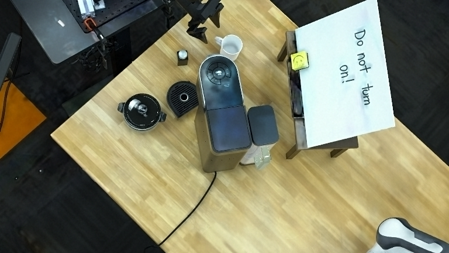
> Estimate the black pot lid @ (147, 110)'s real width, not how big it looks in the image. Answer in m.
Approximately 0.12 meters.
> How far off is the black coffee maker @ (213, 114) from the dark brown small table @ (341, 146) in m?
Roughly 0.43 meters.
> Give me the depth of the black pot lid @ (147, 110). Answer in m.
The camera is 1.95 meters from the black pot lid @ (147, 110).
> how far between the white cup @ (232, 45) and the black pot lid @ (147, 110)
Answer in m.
Somewhere around 0.40 meters.
